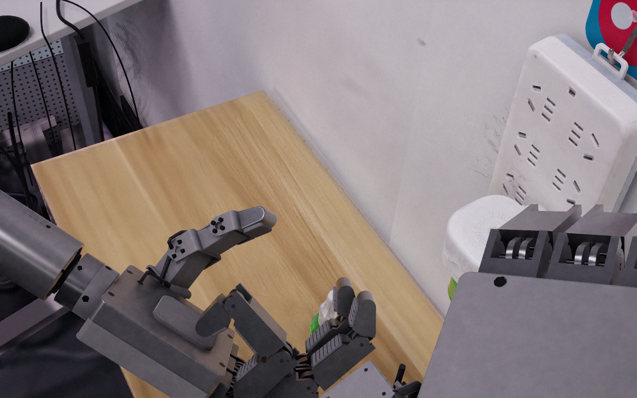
Q: Can you measure the surface at (x=344, y=66) to the surface at (x=226, y=378)?
A: Approximately 36.7 centimetres.
Q: Can you measure the surface at (x=177, y=69) to the surface at (x=531, y=67)?
A: Approximately 96.5 centimetres.
Q: Can you measure the surface at (x=188, y=7) to the surface at (x=109, y=19)?
A: Approximately 62.0 centimetres.
Q: depth of the surface at (x=464, y=364)
A: Approximately 29.6 centimetres.
Q: Do you think the surface at (x=109, y=19) or the surface at (x=188, y=7) is closer to the camera?
A: The surface at (x=188, y=7).
Q: From where this photo was taken, how far away is the surface at (x=226, y=378)?
A: Approximately 55.7 centimetres.
